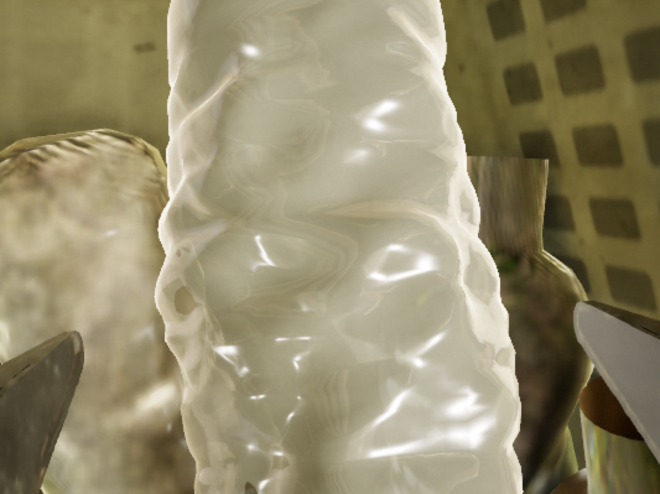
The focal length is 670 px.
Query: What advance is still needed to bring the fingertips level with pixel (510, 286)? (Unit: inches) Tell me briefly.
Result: Approximately 1.4 inches.
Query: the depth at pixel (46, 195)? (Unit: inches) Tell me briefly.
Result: Estimated at 5.9 inches.
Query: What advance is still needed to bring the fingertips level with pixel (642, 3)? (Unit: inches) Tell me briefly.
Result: About 0.8 inches along the axis.
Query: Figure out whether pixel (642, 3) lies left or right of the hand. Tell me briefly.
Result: The answer is right.
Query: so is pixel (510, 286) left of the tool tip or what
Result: no
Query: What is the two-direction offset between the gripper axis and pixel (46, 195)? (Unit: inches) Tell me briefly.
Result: Approximately 2.4 inches left and 0.7 inches up.
